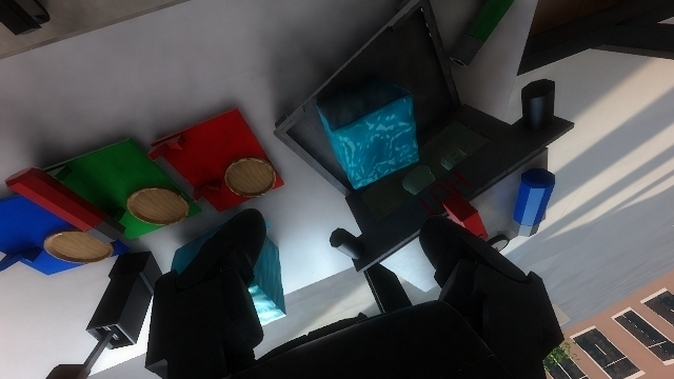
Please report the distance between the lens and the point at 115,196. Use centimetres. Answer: Roughly 20.5 centimetres.
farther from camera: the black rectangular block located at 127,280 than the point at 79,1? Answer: No
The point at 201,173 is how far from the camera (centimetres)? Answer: Roughly 21.5 centimetres.
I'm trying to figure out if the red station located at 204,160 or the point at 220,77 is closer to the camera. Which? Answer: Looks like the point at 220,77.
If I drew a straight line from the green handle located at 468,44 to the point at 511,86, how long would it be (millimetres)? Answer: It comes to 109 millimetres.
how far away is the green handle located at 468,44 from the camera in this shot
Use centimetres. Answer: About 20.3 centimetres from the camera.
